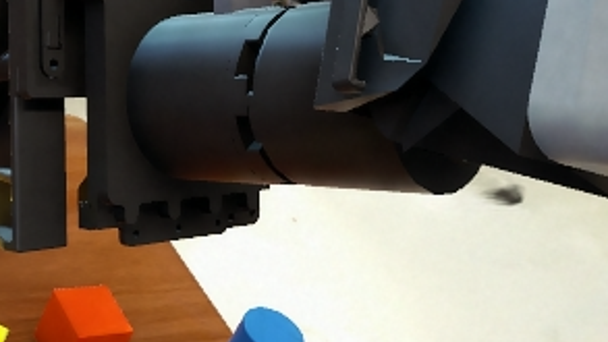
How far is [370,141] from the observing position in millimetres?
284

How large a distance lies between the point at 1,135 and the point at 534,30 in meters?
0.230

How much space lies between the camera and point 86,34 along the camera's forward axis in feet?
1.111

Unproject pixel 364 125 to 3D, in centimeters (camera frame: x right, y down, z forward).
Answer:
(1.6, -1.2, 28.2)

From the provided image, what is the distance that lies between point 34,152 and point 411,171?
0.428 feet

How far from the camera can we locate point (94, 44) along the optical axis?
0.336m

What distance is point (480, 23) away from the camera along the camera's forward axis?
217 mm

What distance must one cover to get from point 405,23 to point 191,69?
10.8 centimetres

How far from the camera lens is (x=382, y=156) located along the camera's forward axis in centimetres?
28.4

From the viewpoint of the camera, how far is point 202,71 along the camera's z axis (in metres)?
0.319

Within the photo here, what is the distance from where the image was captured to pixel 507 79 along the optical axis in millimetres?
206

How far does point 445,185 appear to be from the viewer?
299mm

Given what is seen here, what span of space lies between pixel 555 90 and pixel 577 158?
13 millimetres

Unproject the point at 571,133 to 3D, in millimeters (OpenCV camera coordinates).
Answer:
(47, -7, 191)
